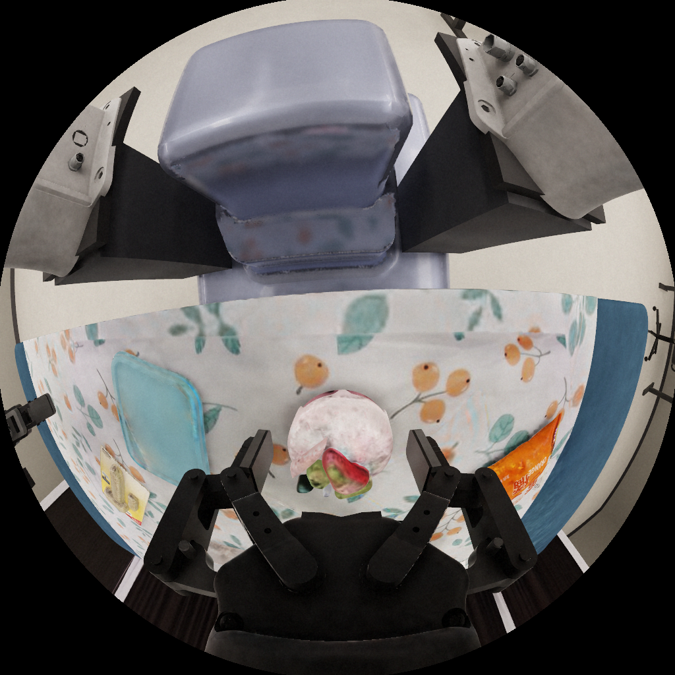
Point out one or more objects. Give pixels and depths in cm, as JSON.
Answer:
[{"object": "yellow package", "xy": [134, 504], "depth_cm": 19.1}, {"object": "blue lid", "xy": [165, 399], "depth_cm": 15.5}, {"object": "orange snack package", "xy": [539, 449], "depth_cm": 14.9}, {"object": "toy cake", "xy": [345, 446], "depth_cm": 13.0}]

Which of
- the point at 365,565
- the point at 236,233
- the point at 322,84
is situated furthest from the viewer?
the point at 236,233

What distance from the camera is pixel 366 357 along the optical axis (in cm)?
15.0

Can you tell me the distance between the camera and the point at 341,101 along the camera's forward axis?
0.314 feet

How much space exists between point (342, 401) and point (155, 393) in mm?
159

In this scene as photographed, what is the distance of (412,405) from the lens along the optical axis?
0.158 metres

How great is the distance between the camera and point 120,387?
155 mm

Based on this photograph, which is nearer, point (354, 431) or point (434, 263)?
point (354, 431)

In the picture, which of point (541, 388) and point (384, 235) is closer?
point (541, 388)

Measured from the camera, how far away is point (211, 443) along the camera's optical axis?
0.167 m

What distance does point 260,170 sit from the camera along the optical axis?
0.153 m

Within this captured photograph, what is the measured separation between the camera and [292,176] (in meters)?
0.173

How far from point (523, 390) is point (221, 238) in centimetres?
52.3

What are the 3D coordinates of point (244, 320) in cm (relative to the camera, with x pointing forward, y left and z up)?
(14.5, 6.0, 1.1)

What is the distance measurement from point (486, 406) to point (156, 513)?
1.467 ft

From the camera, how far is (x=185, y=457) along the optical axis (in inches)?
6.63

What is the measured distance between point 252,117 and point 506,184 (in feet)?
0.593

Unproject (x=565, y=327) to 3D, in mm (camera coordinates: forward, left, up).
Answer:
(144, -211, 9)
